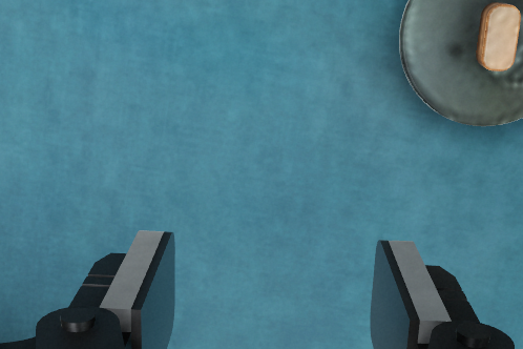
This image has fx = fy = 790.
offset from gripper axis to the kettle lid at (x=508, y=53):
Right: 0.08 metres and up: 0.03 metres
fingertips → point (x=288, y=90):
0.15 metres
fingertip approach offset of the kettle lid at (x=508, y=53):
0.12 metres
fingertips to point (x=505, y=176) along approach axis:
0.14 metres
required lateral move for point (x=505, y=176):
Right
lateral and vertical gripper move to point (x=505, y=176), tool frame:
Right: 0.09 metres and down: 0.02 metres
